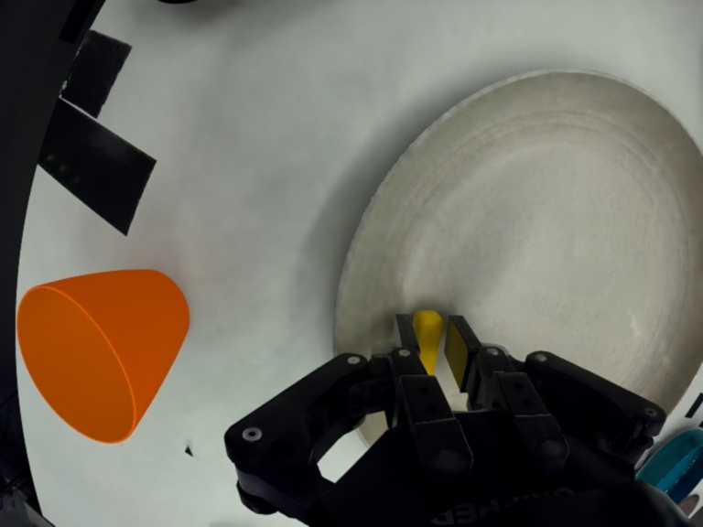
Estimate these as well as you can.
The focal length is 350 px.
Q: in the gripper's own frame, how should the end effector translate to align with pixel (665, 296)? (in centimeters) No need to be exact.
Right: 17 centimetres, up: 1 centimetre
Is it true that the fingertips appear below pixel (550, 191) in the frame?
Yes
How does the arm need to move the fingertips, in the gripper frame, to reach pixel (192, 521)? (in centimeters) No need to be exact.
Left: 19 centimetres, down: 23 centimetres, forward: 1 centimetre
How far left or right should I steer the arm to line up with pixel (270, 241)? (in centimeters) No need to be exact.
Left: 8 centimetres
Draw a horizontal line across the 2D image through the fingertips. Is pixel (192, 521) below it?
Yes
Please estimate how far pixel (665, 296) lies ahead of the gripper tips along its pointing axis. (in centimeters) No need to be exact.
1 centimetre
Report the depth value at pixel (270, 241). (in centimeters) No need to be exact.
17 centimetres
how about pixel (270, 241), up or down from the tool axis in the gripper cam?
Up
